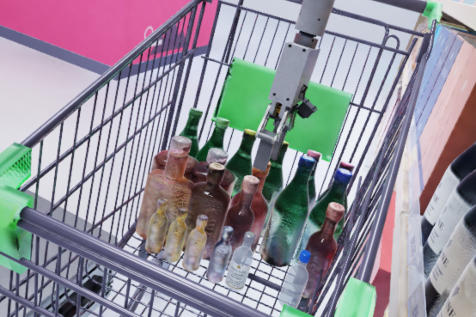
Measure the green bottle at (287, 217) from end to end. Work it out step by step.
True size ≈ 21.5 cm
Edges: (272, 265), (308, 156)
Size in pixels = √((308 − 272)² + (265 − 156)²) = 115 px
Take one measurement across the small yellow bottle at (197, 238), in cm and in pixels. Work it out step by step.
True size ≈ 10.0 cm
Edges: (189, 271), (203, 214)
Size in pixels = √((203 − 189)² + (271 − 214)²) = 59 px
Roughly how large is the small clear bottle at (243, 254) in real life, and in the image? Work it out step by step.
True size ≈ 10.2 cm
Edges: (232, 290), (251, 232)
Size in pixels = √((251 − 232)² + (290 − 232)²) = 61 px
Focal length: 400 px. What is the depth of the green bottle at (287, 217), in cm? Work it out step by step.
Distance from the camera = focal length × true size ÷ size in pixels = 400 × 21.5 ÷ 115 = 74.8 cm
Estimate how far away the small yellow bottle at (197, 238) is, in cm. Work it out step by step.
Distance from the camera = focal length × true size ÷ size in pixels = 400 × 10.0 ÷ 59 = 67.8 cm
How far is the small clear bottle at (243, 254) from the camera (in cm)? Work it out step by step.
Distance from the camera = focal length × true size ÷ size in pixels = 400 × 10.2 ÷ 61 = 66.9 cm
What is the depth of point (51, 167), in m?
0.463
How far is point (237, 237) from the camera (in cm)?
67.3
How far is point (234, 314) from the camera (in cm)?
29.5
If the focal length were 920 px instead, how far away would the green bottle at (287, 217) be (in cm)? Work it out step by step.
Distance from the camera = focal length × true size ÷ size in pixels = 920 × 21.5 ÷ 115 = 172.0 cm
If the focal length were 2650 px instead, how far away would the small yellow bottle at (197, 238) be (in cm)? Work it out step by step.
Distance from the camera = focal length × true size ÷ size in pixels = 2650 × 10.0 ÷ 59 = 449.2 cm
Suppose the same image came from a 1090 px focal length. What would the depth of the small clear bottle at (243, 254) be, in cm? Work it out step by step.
Distance from the camera = focal length × true size ÷ size in pixels = 1090 × 10.2 ÷ 61 = 182.3 cm
